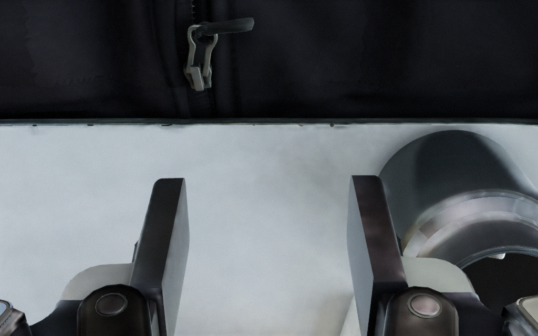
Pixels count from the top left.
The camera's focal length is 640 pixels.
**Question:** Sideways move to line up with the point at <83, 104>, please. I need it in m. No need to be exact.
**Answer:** Left by 0.07 m.

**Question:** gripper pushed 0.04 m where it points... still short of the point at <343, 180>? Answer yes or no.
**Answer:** Yes.

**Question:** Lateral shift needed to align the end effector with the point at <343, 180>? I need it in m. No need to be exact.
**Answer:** Right by 0.03 m.

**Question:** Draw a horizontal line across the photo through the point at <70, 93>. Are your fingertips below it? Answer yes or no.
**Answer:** Yes.

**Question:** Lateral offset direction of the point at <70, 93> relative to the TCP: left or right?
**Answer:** Left.

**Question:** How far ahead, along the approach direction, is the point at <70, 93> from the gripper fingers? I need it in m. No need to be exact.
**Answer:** 0.09 m.

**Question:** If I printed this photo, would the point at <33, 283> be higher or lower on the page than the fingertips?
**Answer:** Lower.

